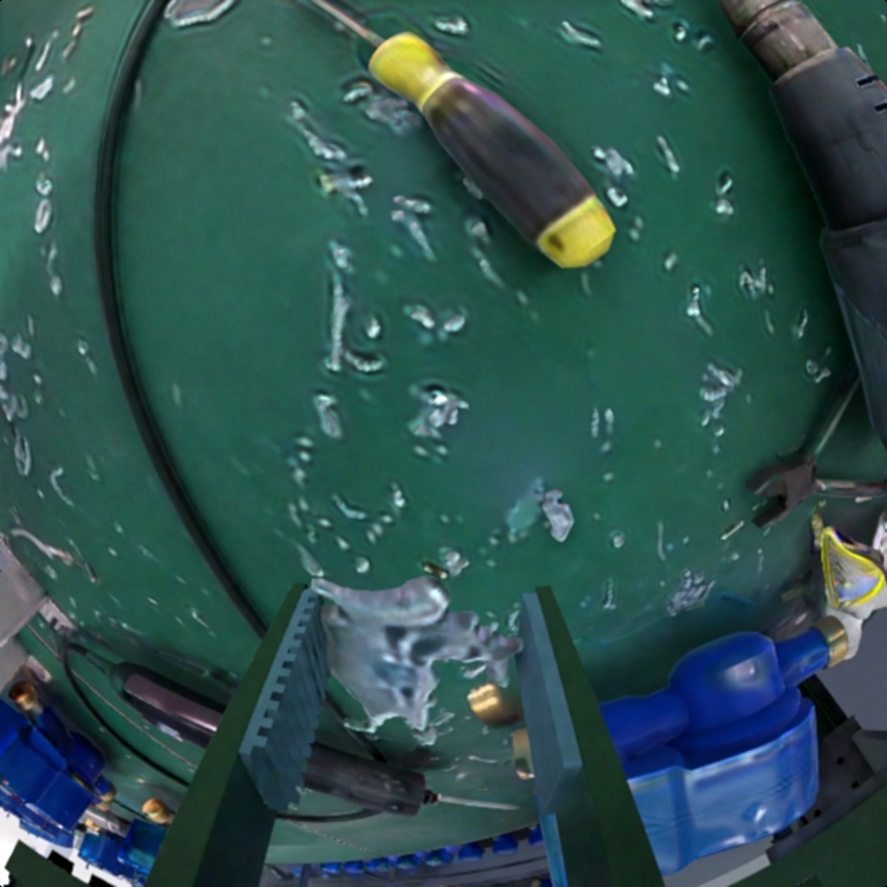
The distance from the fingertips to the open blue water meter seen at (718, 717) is 0.16 metres.
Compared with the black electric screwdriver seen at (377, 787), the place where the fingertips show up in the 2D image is higher.
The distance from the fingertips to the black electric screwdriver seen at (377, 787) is 0.18 metres.
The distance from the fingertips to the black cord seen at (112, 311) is 0.17 metres.
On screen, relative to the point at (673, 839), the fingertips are higher.
